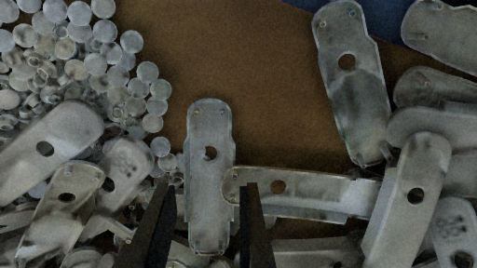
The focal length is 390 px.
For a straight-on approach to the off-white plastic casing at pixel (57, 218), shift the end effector 3.5 in left and 1.7 in down.
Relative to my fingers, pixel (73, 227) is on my left.
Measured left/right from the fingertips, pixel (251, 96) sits 0.8 in right.
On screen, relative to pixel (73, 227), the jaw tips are higher.
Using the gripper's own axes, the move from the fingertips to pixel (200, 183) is 0.4 in left, 1.1 in down and 2.2 in forward.
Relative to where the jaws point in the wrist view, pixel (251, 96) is 0.9 in up.
